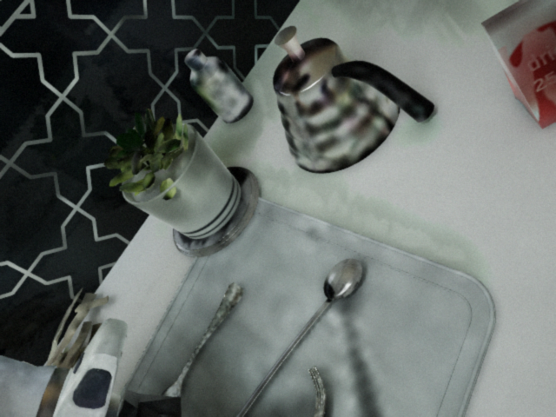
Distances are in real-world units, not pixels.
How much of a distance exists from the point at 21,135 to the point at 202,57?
26.6cm

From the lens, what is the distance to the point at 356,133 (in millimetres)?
664

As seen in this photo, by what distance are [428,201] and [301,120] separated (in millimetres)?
176

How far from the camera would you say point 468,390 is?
46.9cm

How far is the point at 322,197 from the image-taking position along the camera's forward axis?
682mm

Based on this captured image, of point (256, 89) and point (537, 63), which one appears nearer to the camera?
point (537, 63)

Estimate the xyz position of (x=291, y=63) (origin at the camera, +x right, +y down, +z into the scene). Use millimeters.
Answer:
(16, -169, 654)

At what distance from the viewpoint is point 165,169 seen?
673 millimetres

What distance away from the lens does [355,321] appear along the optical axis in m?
0.563

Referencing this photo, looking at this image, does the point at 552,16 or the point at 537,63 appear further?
the point at 537,63

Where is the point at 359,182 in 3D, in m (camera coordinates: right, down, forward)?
(0.096, -0.030, 0.663)

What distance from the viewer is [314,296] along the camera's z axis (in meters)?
0.606

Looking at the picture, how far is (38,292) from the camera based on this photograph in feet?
2.502

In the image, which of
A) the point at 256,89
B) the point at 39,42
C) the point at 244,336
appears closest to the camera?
the point at 244,336

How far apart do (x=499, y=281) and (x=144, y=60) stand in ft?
1.802

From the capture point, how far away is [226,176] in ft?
2.354

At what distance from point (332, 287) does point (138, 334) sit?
11.47 inches
